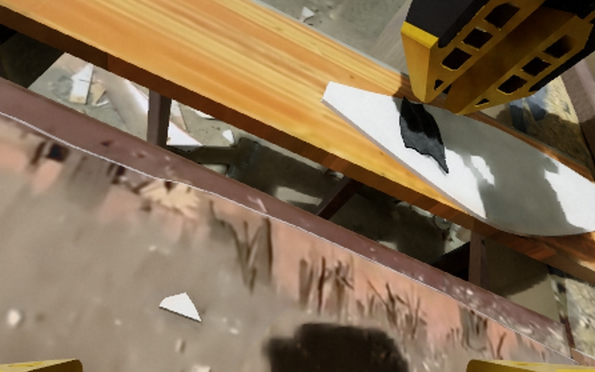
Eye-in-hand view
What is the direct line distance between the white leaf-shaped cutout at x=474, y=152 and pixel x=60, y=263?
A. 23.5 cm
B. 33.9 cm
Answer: A
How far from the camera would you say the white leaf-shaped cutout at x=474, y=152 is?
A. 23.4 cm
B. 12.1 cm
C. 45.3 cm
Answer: A
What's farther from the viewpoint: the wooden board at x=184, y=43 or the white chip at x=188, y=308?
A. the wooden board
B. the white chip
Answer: A
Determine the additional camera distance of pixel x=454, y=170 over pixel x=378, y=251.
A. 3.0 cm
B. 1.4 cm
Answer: A
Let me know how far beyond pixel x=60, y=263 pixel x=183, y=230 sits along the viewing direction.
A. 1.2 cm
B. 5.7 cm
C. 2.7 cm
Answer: C
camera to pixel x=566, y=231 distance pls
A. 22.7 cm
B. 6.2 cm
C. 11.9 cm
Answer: A
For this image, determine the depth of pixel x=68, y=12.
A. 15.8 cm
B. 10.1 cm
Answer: A
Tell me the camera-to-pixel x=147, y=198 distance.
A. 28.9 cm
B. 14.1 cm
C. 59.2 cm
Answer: B
